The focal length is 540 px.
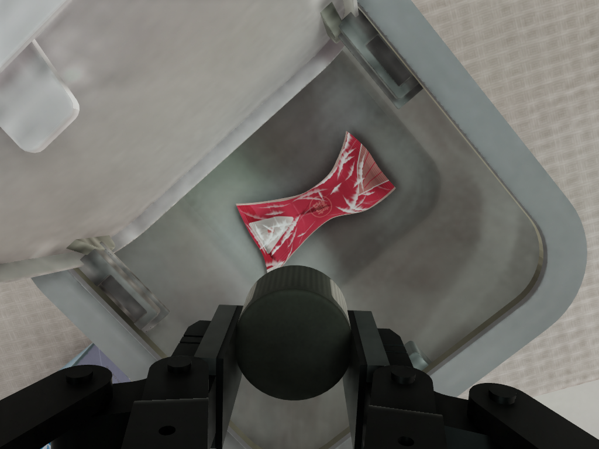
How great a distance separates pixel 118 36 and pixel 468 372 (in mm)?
142

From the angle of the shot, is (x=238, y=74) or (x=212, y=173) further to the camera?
(x=212, y=173)

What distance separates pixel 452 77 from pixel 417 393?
0.304 feet

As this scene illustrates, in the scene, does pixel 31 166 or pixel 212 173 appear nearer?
pixel 31 166

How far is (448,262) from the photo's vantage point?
251 mm

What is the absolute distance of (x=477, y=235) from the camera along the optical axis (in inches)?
9.71

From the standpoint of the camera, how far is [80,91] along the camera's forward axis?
100mm

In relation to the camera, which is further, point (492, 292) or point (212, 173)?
point (212, 173)

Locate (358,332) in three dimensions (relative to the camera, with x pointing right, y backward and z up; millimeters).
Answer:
(15, -135, -27)

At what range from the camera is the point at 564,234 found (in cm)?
16.4

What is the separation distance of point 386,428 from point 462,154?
16.9 cm

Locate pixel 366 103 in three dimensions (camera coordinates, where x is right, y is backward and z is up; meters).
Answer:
(0.039, -0.314, 0.070)

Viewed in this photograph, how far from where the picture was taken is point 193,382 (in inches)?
4.15

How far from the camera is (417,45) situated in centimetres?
15.3

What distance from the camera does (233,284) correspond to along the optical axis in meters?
0.303

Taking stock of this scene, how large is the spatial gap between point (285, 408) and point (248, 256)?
0.122 meters

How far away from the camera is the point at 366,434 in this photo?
3.23 inches
